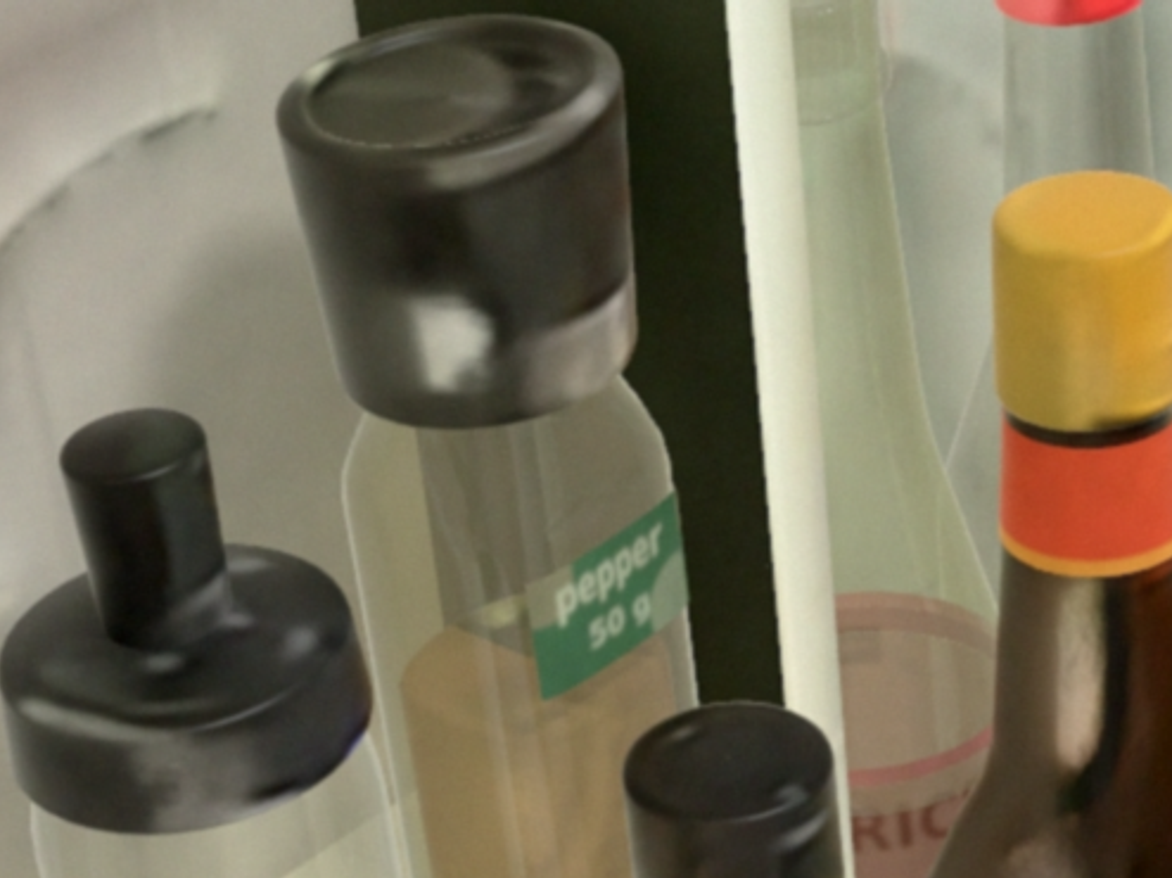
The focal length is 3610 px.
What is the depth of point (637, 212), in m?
0.630
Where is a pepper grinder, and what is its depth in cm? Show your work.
Position in the image: (525, 679)
Opposite edges: (351, 550), (675, 493)
Apparent size = √((675 - 351)² + (550 - 493)²) = 329 px
Physical size ≈ 5.8 cm
Depth = focal length × physical size / apparent size = 3610 × 5.8 / 329 = 63.6 cm
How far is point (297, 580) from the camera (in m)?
0.616
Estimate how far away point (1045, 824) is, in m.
0.663
